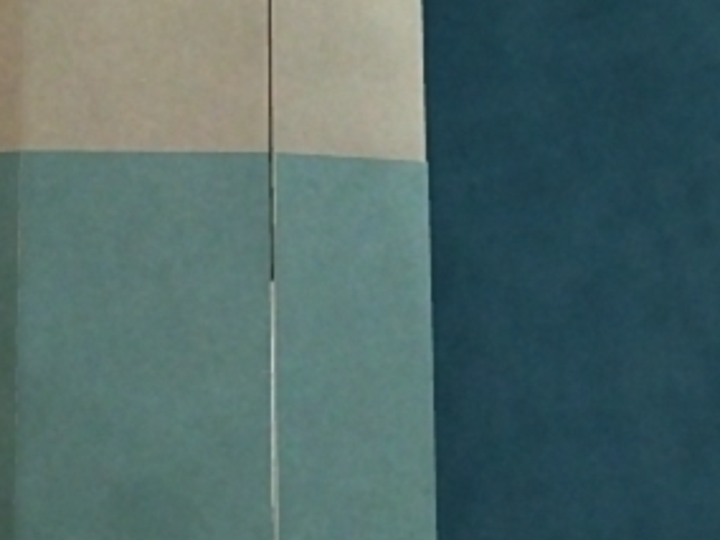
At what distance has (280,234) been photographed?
86 millimetres

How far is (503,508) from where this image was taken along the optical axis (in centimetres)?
20.2

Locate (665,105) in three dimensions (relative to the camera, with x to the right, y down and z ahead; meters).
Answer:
(0.073, -0.042, 0.211)

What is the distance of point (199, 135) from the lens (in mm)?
83

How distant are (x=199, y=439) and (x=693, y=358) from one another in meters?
0.160

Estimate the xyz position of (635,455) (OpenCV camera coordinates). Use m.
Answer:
(0.062, 0.043, 0.209)

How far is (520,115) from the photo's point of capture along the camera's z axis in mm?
203

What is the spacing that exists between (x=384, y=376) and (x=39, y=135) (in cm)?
4.8

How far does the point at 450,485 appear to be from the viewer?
19.9cm

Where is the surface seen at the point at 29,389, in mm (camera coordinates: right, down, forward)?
(-35, 13, 79)

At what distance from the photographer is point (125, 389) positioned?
8.1 centimetres

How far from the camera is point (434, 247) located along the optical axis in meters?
0.198

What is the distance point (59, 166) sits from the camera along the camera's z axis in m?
0.079

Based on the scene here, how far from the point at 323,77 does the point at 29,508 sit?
0.057m

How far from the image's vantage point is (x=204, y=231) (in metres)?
0.084
